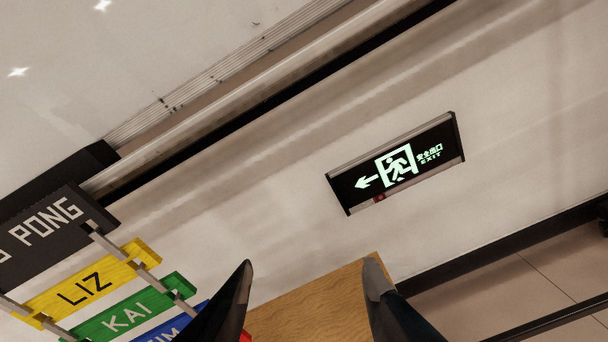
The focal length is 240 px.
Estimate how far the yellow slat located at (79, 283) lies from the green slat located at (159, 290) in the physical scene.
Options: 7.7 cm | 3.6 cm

7.7 cm

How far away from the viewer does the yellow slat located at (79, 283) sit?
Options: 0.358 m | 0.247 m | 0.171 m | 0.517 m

0.247 m

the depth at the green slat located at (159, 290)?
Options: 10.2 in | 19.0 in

10.2 in

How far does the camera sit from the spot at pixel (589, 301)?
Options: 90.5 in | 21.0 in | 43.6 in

21.0 in

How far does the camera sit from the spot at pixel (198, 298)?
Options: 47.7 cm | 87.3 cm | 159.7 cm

87.3 cm

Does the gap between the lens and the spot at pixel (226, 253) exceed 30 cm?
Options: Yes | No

Yes

